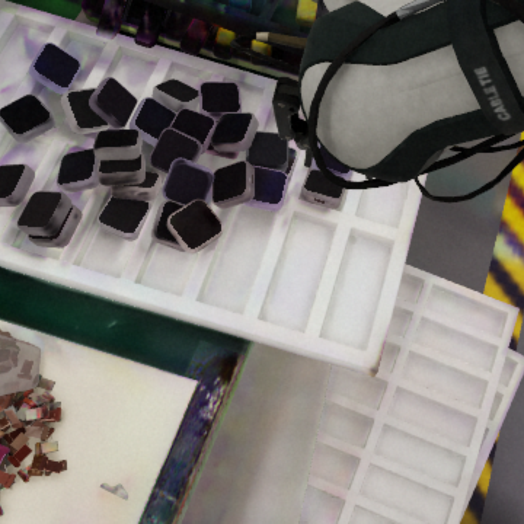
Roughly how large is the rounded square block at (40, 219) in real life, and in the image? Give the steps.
Real size ≈ 5.1 cm
Opposite edges: (32, 235), (56, 192)
Size in pixels = √((56 - 32)² + (235 - 192)²) = 49 px
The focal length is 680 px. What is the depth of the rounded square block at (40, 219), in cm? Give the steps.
Depth = focal length · real size / size in pixels = 680 · 5.1 / 49 = 70.8 cm
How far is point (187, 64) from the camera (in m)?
0.83
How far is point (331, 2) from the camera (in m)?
0.46
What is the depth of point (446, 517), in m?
1.06
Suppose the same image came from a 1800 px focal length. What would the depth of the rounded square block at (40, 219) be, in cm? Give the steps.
Depth = focal length · real size / size in pixels = 1800 · 5.1 / 49 = 187.3 cm
